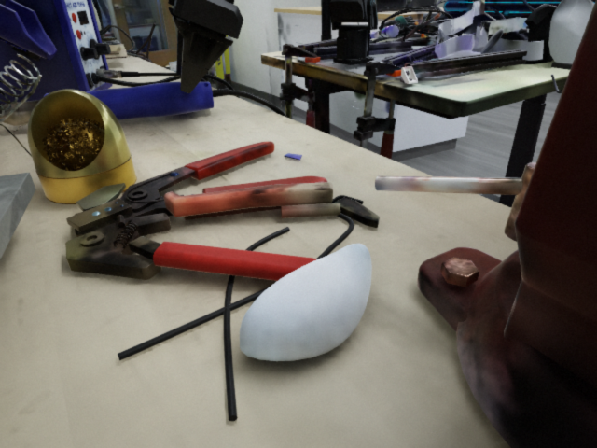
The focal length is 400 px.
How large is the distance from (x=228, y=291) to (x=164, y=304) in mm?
31

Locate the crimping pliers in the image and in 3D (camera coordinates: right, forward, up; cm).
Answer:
[83, 256], at (-11.6, 21.8, -1.7)

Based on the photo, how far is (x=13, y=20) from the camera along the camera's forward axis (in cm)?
45.2

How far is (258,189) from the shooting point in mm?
259

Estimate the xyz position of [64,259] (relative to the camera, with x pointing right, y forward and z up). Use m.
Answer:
(-0.133, 0.231, -0.020)

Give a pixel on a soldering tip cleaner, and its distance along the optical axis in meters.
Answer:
(77, 155), 0.285 meters

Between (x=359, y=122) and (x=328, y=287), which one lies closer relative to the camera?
(x=328, y=287)

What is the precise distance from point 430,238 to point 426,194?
0.060m

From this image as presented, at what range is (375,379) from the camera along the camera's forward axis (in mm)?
154

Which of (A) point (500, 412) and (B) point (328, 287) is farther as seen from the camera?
(B) point (328, 287)

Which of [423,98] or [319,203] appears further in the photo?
[423,98]

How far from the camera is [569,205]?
0.316ft

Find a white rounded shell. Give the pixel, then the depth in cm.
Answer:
[293,314], 15.1 cm

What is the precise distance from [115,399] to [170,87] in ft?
1.282

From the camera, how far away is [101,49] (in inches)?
22.79

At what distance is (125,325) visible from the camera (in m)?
0.183

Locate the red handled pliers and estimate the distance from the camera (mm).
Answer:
(107, 205), 259 mm

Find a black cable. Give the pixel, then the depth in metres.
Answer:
[255,97], 0.498 metres

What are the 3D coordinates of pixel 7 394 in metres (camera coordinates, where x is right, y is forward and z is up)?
(-0.110, 0.153, -0.064)

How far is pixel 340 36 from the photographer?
845 millimetres

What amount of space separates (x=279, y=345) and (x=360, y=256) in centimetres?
5.4

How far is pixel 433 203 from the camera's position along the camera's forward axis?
0.279 meters
